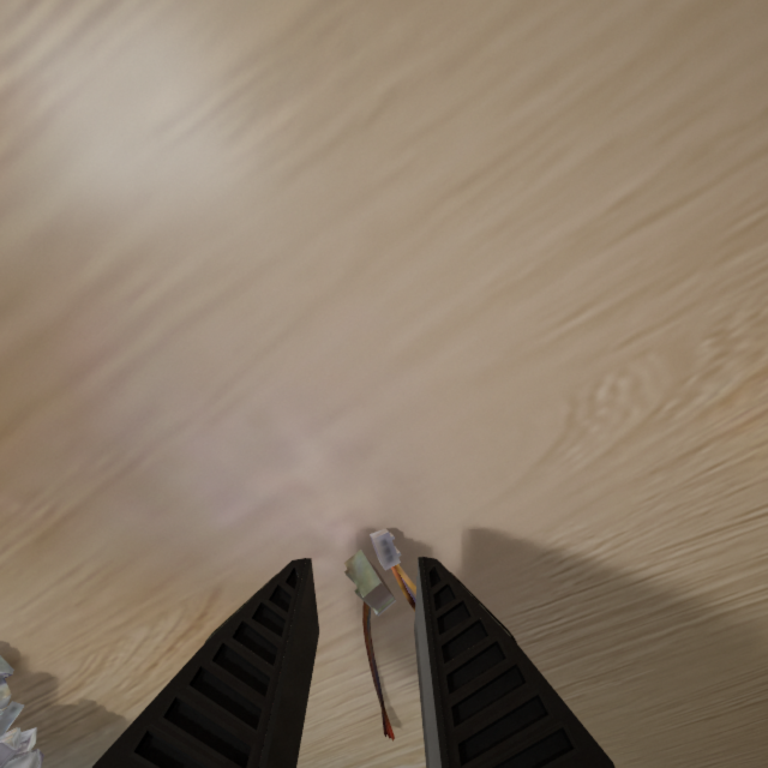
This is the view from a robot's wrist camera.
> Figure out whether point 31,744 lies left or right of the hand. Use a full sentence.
Horizontally, point 31,744 is offset from the gripper to the left.
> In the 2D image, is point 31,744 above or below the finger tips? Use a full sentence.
In the 2D image, point 31,744 is below the finger tips.
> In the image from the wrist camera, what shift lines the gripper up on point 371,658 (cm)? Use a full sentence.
Centering the claw on point 371,658 means moving it 0 centimeters right and 6 centimeters down.
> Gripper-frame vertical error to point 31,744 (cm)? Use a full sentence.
Seen from the wrist camera, point 31,744 sits off the gripper axis vertically, at 9 centimeters down.
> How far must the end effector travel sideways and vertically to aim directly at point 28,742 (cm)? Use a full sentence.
The gripper is lined up with point 28,742 once it moves 12 centimeters left and 9 centimeters down.
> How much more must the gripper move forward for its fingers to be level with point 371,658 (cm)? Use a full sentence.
Moving straight along its axis, the tool tip reaches the level of point 371,658 after 2 centimeters.
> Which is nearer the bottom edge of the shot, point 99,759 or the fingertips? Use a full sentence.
Point 99,759 is closer to the bottom edge than the fingertips.
